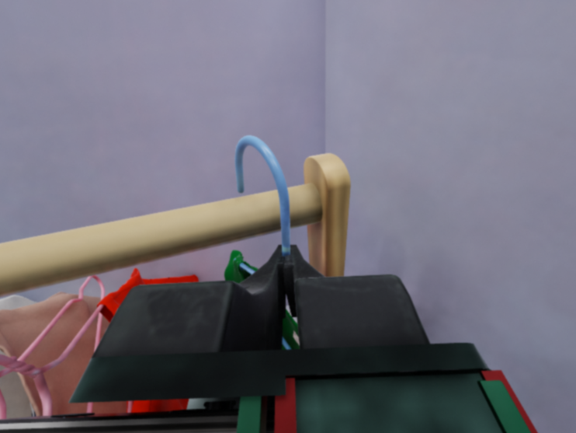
Operator: What's the z-distance of the point at x=522, y=95 from the camera (cm)? Digits only.
Robot: 18.4
Operator: What margin of depth does the point at x=180, y=171 have over the wooden clothes rack located at x=123, y=252 (cm)? Digits only.
Robot: 28.4
Operator: Depth to the blue hanger located at x=270, y=155, please. Report lengths in cm. Digits only.
Robot: 9.3
Operator: Range to the pink hanger located at x=29, y=352 (cm)? Digits only.
Robot: 17.3
